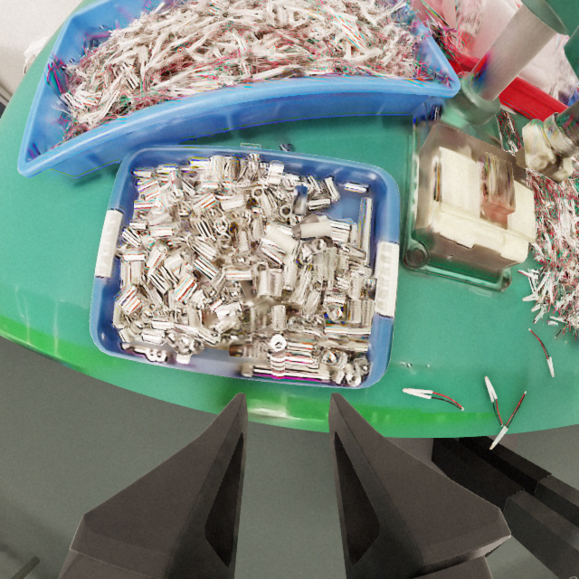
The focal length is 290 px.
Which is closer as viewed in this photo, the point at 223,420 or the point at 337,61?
the point at 223,420

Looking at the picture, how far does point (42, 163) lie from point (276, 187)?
0.608ft

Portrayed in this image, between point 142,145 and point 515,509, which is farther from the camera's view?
point 515,509

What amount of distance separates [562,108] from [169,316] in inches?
17.42

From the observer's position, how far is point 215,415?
3.055 feet

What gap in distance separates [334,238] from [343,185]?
0.046 m

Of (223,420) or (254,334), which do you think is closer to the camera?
(223,420)

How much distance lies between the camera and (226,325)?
0.183 meters

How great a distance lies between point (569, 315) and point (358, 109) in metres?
0.305

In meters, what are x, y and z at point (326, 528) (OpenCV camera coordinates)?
(0.148, 0.969, 0.904)

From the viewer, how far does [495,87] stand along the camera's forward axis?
0.163 m

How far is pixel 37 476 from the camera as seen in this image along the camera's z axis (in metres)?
0.871

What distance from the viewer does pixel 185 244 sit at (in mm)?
197

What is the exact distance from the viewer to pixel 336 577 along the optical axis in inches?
34.67

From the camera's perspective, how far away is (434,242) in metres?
0.194

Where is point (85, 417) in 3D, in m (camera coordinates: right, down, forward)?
(-0.830, 0.521, 0.911)

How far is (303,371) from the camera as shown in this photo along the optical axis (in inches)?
7.39

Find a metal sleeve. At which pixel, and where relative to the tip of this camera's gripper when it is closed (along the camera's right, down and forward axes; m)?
(301, 190), offset (0.009, -0.110, 0.081)
